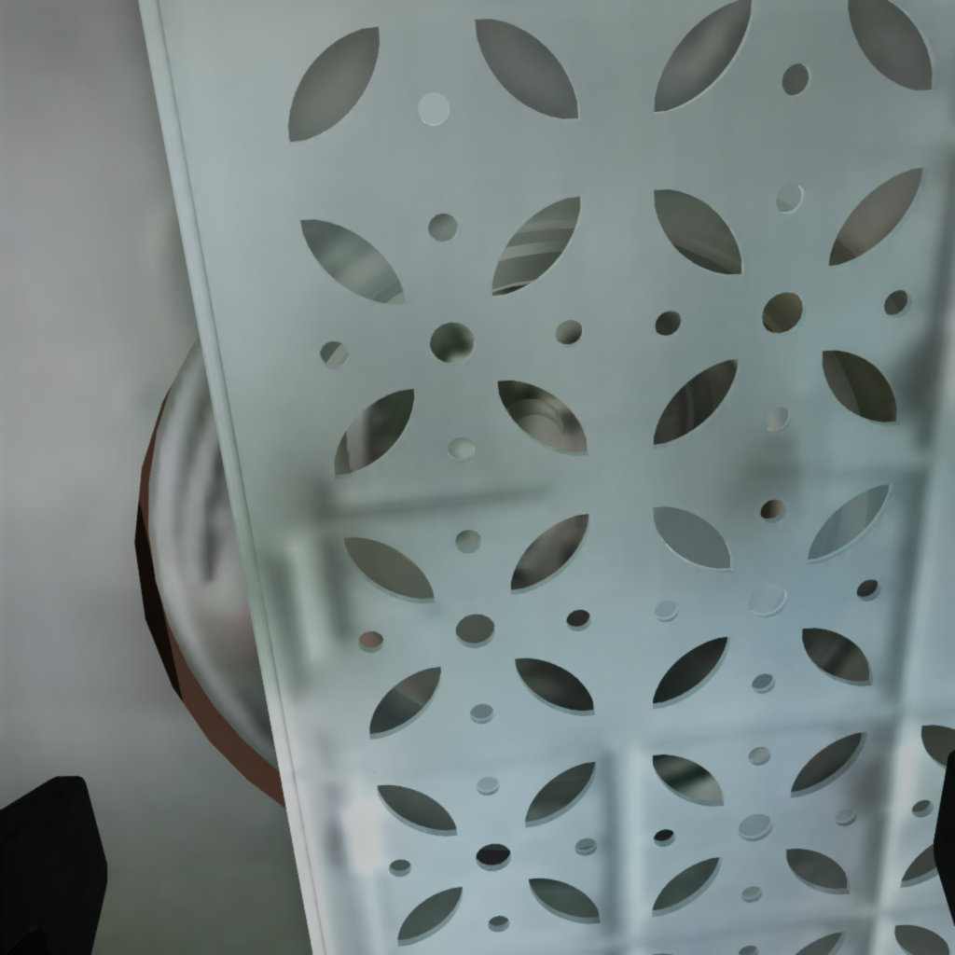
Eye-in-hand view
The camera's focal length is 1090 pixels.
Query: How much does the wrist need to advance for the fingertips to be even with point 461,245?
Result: 33 mm ahead.
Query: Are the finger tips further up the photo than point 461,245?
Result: No.
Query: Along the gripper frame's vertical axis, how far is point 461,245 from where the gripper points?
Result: Shift 51 mm up to line up.
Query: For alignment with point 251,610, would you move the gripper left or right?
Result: Should be left.
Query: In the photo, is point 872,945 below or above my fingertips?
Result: Point 872,945 appears below the fingertips in the photo.
